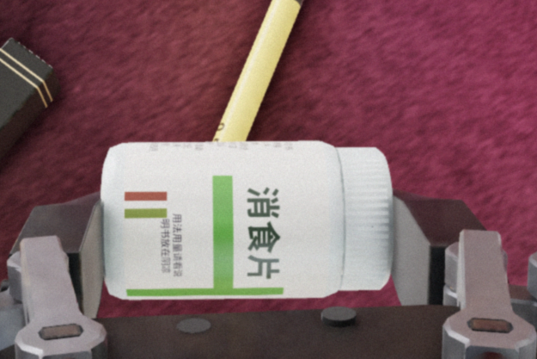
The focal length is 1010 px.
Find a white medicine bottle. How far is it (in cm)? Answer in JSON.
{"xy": [190, 195], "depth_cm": 20.5}
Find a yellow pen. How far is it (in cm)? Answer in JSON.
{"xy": [243, 107], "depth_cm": 30.7}
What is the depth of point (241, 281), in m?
0.208
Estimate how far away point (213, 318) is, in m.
0.142
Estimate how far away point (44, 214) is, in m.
0.192
